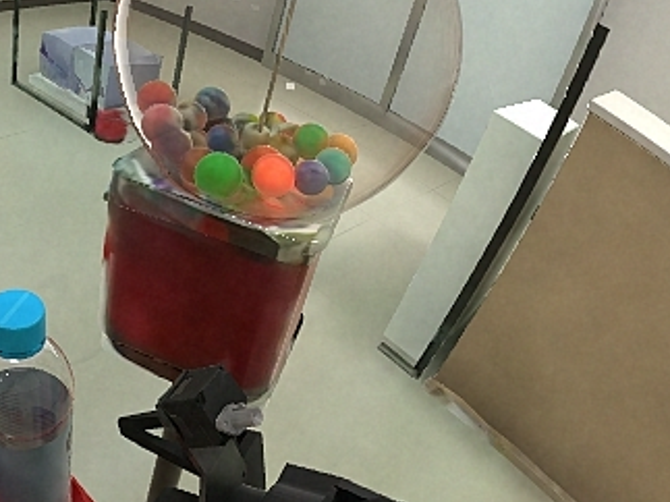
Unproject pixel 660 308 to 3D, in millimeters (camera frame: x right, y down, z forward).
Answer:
(786, 97, 1243)

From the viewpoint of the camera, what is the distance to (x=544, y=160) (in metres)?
1.304

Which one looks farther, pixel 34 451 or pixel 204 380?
pixel 34 451

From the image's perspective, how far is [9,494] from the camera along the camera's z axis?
0.278 meters

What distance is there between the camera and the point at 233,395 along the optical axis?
0.226 m

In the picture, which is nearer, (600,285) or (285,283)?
(285,283)

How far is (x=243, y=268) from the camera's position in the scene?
1.398ft

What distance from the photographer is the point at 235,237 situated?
41.1 cm

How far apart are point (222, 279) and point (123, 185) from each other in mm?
103

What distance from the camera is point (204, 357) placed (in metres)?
0.474

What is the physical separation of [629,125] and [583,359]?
582mm

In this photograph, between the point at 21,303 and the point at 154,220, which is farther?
the point at 154,220

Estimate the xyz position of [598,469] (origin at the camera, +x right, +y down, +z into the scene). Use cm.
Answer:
(76.3, 55.3, 143.0)

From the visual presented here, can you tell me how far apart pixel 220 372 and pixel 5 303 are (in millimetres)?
109

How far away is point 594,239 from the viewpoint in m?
1.302

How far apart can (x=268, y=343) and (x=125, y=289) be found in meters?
0.126

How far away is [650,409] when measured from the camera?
1.310 metres

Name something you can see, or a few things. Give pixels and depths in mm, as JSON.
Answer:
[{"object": "blue capped bottle", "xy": [25, 463], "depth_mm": 262}, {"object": "candy dispenser", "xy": [305, 61], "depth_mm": 295}]
